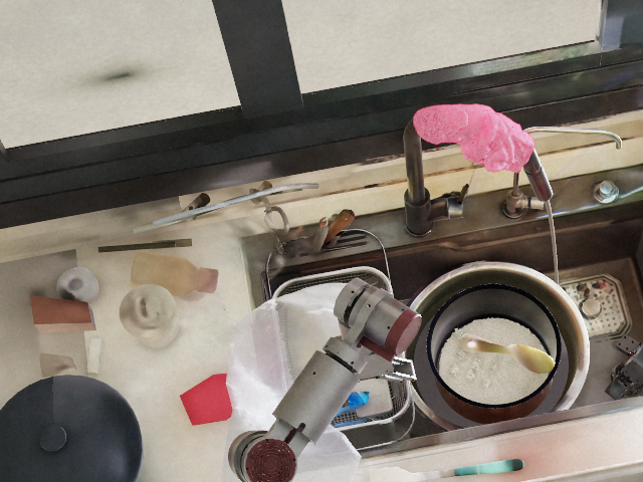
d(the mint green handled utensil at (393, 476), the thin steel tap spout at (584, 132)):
65 centimeters.
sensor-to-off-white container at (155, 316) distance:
261 centimeters.
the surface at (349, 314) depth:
211 centimeters.
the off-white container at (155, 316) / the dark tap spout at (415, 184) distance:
49 centimeters.
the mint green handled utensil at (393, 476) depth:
254 centimeters.
